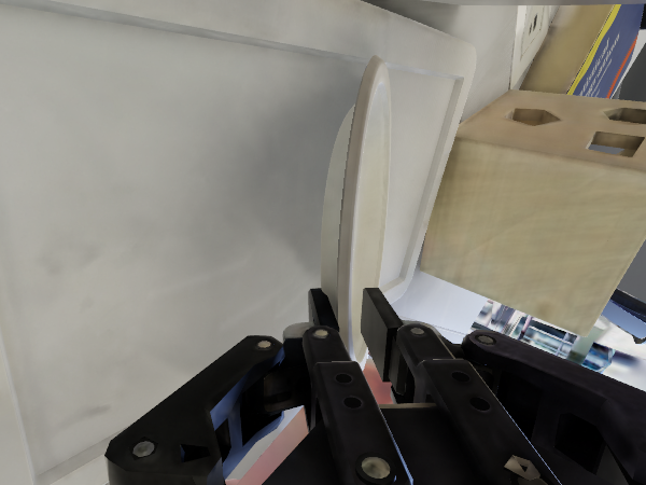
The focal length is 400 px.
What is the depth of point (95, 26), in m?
0.111
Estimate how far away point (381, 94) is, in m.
0.194
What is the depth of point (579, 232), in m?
0.283
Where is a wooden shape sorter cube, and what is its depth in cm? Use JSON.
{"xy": [542, 212], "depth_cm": 29.4}
